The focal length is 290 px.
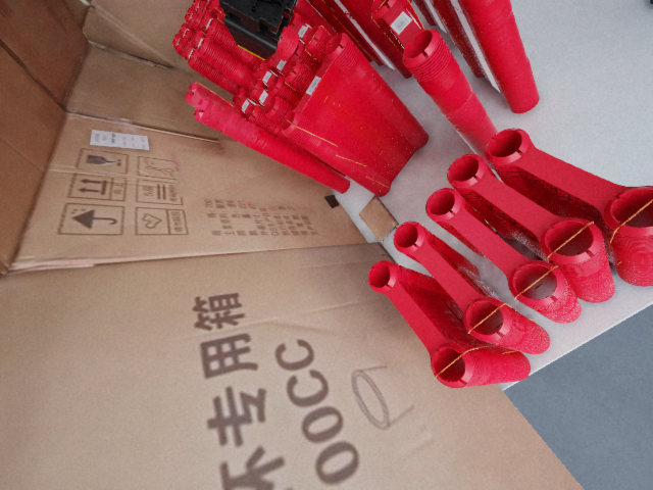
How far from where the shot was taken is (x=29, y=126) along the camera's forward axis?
0.415 m

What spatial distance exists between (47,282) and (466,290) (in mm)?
420

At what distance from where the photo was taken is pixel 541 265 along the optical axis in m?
0.225

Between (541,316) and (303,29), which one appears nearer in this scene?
(541,316)

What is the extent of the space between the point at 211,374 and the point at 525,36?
661 mm

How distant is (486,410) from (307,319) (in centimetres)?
23.0

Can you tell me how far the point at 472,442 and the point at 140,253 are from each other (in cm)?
43.9

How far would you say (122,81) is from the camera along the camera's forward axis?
0.721 meters

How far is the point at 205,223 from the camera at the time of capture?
0.450 m

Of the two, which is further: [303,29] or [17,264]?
[303,29]

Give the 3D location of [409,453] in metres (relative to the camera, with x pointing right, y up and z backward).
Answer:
(0.078, -0.196, -0.268)

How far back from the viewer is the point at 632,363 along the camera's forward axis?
2.532 feet

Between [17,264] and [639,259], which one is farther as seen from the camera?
[17,264]

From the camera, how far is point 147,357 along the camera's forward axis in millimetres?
267

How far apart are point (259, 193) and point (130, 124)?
0.975ft

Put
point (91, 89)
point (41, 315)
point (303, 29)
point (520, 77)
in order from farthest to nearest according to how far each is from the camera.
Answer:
1. point (91, 89)
2. point (303, 29)
3. point (520, 77)
4. point (41, 315)

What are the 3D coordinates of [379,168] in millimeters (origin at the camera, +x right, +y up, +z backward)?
(97, 141, -529)

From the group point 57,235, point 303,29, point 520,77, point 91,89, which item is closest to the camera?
point 57,235

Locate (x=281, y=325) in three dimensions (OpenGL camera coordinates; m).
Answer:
(-0.054, -0.095, -0.337)

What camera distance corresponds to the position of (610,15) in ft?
1.280

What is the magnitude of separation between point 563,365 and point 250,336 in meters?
1.004

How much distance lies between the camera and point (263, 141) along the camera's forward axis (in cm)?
48.5

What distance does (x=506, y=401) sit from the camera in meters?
0.345
